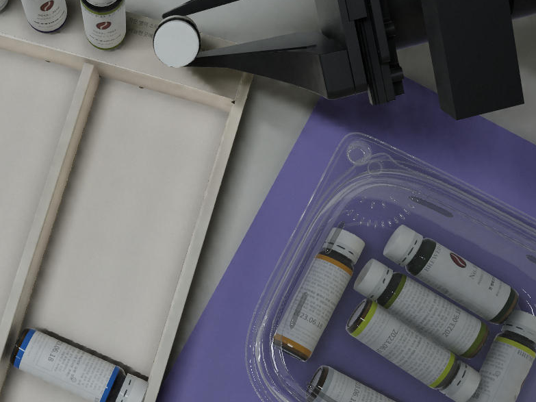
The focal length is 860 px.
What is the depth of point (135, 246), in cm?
51.5
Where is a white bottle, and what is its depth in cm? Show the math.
Position in the image: (41, 348)
Endpoints: (15, 344), (120, 390)
Size in the image = √((120 - 15)² + (390 - 344)²) = 115 px
Actual size ≈ 6.4 cm
Depth = focal length · actual size / size in the image = 860 · 6.4 / 115 = 47.9 cm
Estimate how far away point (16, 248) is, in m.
0.513
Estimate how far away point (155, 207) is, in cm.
51.9
